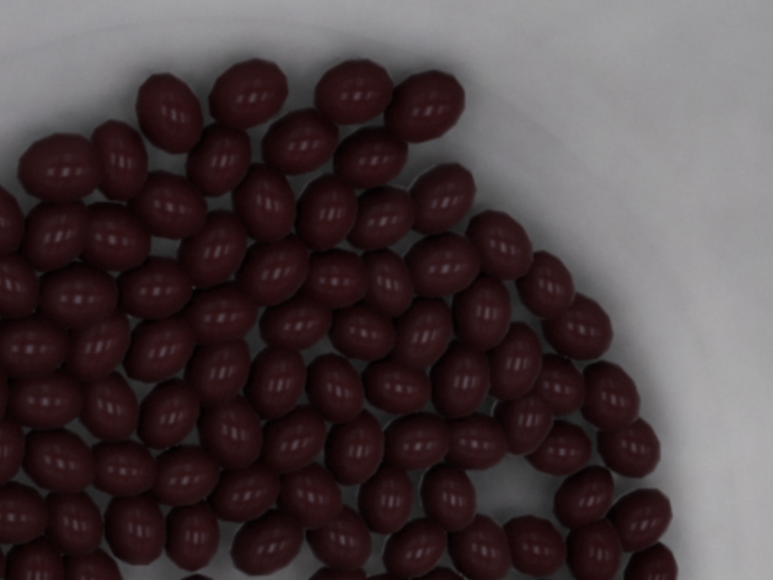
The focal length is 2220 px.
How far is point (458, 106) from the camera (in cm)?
18.3
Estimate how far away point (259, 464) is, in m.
0.191
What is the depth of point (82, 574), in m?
0.188
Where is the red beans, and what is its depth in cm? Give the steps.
Location: (358, 157)
Endpoints: (271, 61), (271, 305)
Apparent span = 305 - 61 = 244 px
Actual span ≈ 2.0 cm
Distance from the camera = focal length * actual span / apparent span = 2220 * 2.0 / 244 = 18.2 cm
